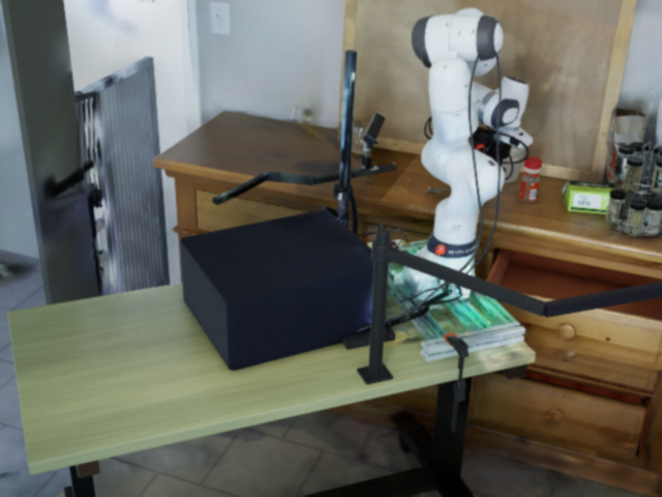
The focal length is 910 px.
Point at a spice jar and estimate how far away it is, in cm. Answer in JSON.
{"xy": [654, 220], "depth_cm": 253.7}
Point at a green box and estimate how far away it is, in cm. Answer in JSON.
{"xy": [573, 189], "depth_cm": 270.0}
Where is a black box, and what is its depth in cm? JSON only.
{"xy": [273, 298], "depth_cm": 210.9}
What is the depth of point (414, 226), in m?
2.813
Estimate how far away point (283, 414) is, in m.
2.048
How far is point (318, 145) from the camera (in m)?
3.137
